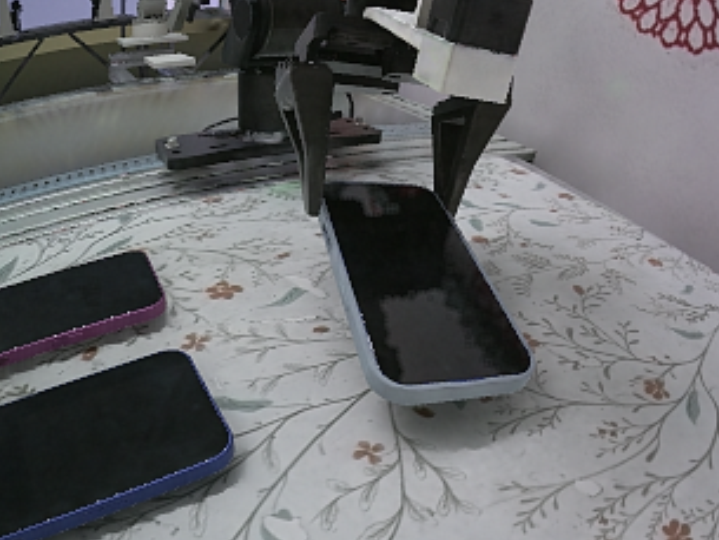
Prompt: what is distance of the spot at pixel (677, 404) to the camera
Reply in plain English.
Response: Depth: 21.8cm.

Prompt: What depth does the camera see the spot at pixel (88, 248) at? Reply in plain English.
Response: Depth: 31.4cm.

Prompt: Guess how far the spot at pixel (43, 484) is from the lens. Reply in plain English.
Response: Roughly 15.1cm.

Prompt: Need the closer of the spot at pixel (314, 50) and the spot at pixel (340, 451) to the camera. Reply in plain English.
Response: The spot at pixel (340, 451) is nearer.

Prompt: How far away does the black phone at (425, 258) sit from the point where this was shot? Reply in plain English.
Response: It's roughly 25.2cm from the lens.

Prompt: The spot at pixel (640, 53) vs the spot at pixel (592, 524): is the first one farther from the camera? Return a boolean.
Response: true

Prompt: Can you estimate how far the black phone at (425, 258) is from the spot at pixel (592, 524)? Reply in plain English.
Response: Somewhere around 14.6cm.

